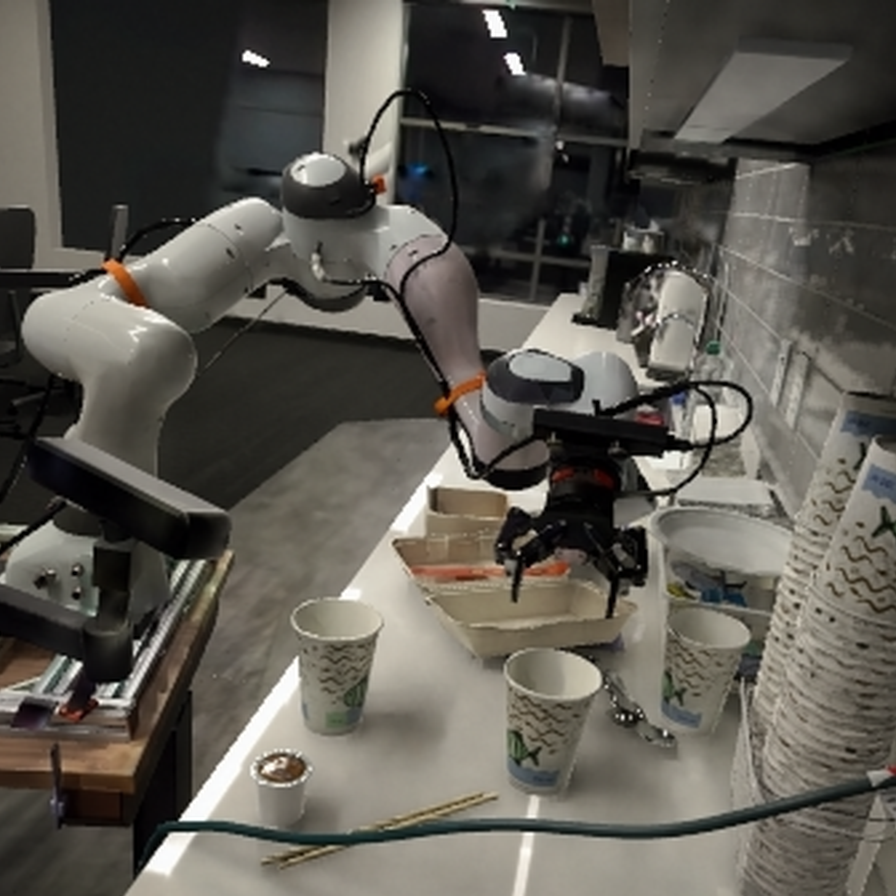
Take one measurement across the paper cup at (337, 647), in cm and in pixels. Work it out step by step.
True span: about 13.6 cm
Edge pixels: (337, 597), (337, 735)
Span in the image = 735 - 597 = 138 px
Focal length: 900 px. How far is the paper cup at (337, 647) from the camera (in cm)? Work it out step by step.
Distance from the camera = focal length * true span / span in the image = 900 * 13.6 / 138 = 88.7 cm
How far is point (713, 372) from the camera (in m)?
2.037
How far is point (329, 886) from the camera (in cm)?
69.5
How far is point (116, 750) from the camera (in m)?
0.980
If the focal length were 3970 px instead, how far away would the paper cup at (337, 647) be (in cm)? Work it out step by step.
Distance from the camera = focal length * true span / span in the image = 3970 * 13.6 / 138 = 391.2 cm
